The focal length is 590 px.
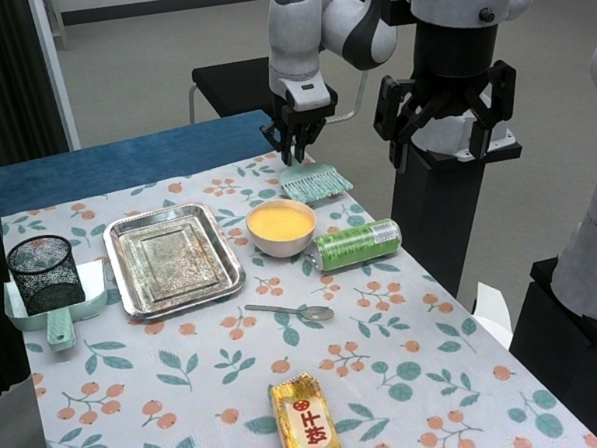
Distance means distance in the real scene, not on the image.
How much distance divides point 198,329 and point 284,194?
1.192ft

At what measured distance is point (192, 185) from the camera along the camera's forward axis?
1.153 metres

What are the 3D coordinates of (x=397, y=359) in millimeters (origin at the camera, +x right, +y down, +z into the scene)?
(137, 188, 807)

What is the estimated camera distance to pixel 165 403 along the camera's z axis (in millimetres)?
757

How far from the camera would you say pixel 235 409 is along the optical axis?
2.454 ft

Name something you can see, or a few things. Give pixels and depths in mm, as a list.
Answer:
- metal tray (178,278): 941 mm
- mint green brush (329,183): 1105 mm
- gold snack package (300,427): 674 mm
- grey spoon (322,314): 876 mm
- bowl (267,230): 973 mm
- green can (330,256): 920 mm

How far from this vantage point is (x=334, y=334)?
0.846m

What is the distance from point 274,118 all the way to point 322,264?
0.318 m

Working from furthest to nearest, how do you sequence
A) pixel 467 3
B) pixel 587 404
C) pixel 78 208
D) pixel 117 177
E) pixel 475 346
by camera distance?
pixel 117 177 > pixel 78 208 > pixel 587 404 > pixel 475 346 > pixel 467 3

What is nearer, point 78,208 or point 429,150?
point 78,208

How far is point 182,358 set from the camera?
0.816 m

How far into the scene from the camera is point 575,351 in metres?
0.852

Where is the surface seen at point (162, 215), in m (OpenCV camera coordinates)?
(-0.241, -0.015, 1.058)

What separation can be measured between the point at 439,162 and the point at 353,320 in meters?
0.464

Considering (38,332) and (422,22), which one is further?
(38,332)

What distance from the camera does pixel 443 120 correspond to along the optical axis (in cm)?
117.5

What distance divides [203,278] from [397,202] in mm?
610

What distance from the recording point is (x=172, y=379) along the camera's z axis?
788 mm
